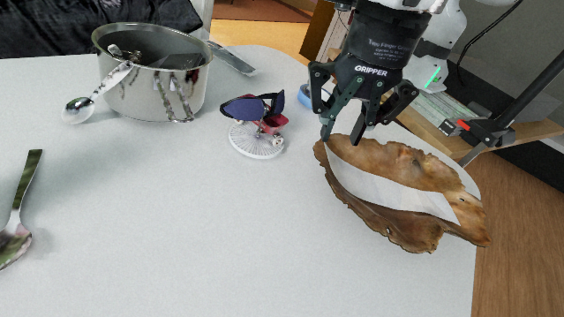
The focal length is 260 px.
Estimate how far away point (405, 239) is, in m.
0.334
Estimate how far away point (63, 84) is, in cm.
42.1
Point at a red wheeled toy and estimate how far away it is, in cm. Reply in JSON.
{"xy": [267, 126], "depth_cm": 43.4}
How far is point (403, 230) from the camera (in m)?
0.366
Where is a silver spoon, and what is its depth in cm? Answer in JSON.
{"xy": [3, 252], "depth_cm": 22.8}
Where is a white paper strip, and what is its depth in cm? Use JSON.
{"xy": [364, 181], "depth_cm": 44.9}
